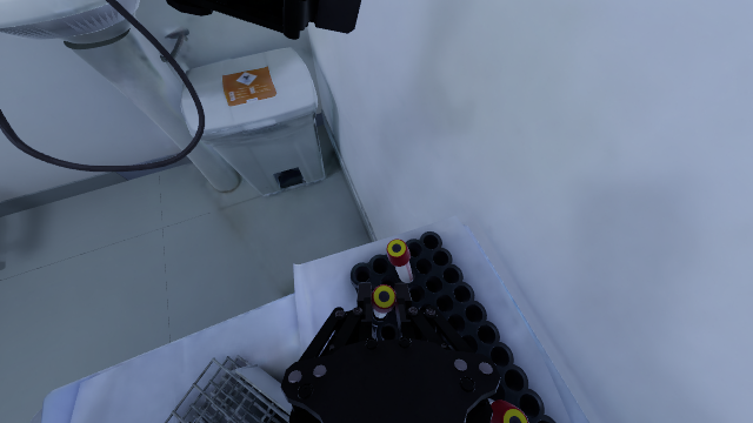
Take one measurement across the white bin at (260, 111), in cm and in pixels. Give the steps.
Physical size ≈ 51.4 cm
Edge pixels: (244, 56), (276, 192)
Size in the image = √((276 - 244)² + (192 - 56)²) = 140 px
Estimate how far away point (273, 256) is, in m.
1.07
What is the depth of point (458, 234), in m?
0.28
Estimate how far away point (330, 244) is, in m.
1.09
